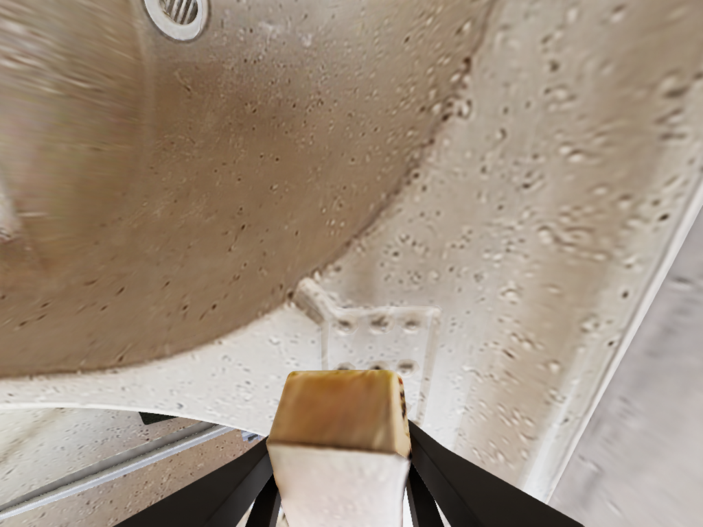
Prompt: depth of the long light-grey rod at pixel (103, 468)
Response: 35.5 cm

Prompt: i need the depth for the spot at pixel (277, 474)
Response: 10.2 cm

Prompt: farther from camera: the spot at pixel (336, 488) or the spot at pixel (196, 78)?
Response: The spot at pixel (196, 78)

Prompt: Where along the depth axis is the spot at pixel (68, 53), counting from the camera?
Response: 22.1 cm

